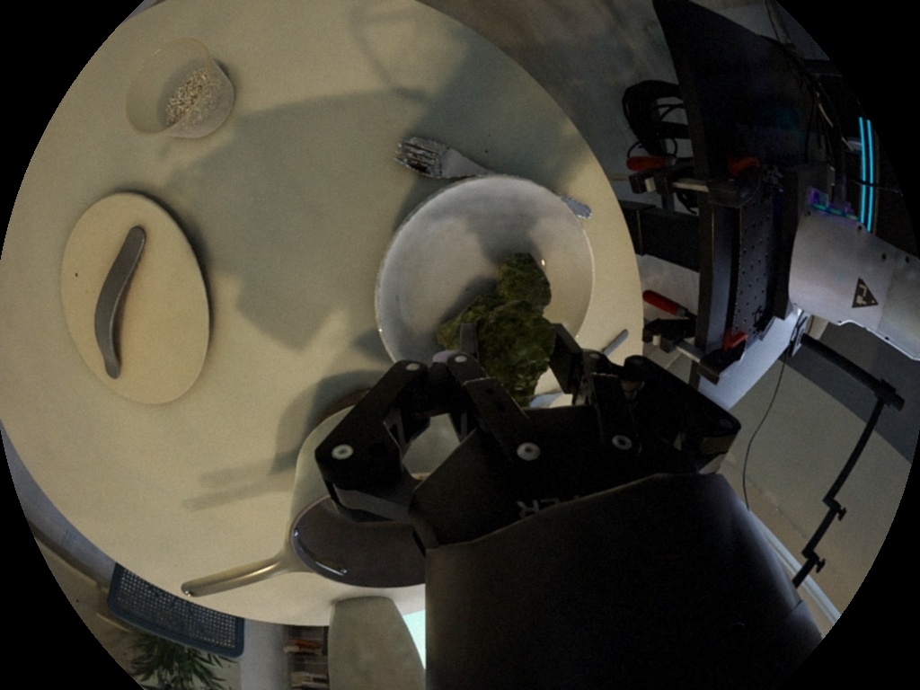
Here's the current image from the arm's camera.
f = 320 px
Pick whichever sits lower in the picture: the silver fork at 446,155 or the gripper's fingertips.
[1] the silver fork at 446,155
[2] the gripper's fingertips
[2]
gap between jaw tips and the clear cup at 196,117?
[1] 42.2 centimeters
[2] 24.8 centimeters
[2]
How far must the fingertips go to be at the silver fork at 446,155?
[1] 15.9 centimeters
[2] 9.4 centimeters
[1]
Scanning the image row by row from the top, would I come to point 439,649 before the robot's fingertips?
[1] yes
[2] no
[2]
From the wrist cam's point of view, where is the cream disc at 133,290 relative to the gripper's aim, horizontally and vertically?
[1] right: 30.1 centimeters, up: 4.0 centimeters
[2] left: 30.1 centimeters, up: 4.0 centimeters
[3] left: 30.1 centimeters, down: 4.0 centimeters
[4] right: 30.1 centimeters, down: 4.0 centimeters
[2]
